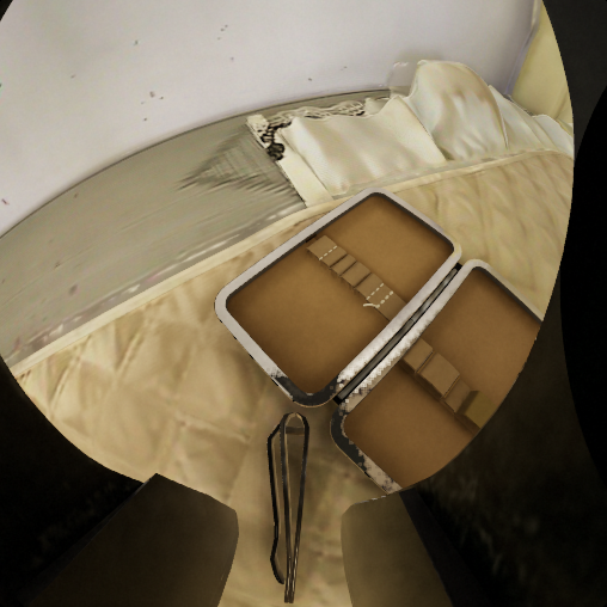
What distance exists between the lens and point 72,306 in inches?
5.32

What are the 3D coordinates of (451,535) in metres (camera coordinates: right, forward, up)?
(0.014, 0.019, -0.022)

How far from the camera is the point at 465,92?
19.3 centimetres

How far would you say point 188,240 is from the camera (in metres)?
0.155

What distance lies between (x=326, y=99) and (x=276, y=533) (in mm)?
325

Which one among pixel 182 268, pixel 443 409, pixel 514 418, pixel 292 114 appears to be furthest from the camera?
pixel 292 114

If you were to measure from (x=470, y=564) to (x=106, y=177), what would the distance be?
28.1 centimetres

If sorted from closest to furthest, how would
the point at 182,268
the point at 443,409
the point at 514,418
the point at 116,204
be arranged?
the point at 514,418 → the point at 443,409 → the point at 182,268 → the point at 116,204

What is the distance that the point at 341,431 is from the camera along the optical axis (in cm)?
8.9

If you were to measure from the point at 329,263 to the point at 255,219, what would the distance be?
0.062 metres

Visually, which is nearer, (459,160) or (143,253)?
(143,253)

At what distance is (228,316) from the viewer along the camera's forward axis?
4.28 inches

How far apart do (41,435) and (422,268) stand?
13.6cm

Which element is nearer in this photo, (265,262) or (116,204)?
(265,262)

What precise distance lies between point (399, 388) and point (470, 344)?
0.123 feet

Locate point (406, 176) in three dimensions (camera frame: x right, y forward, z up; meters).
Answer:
(0.072, 0.182, 0.088)

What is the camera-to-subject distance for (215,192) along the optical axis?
17.4cm

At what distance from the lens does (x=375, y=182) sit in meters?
0.178

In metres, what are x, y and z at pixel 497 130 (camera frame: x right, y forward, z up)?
(0.183, 0.201, 0.162)

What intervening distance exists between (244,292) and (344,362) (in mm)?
49

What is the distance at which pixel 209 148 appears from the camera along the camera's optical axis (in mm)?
200

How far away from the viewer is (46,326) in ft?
0.422

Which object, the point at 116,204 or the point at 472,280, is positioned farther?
the point at 116,204
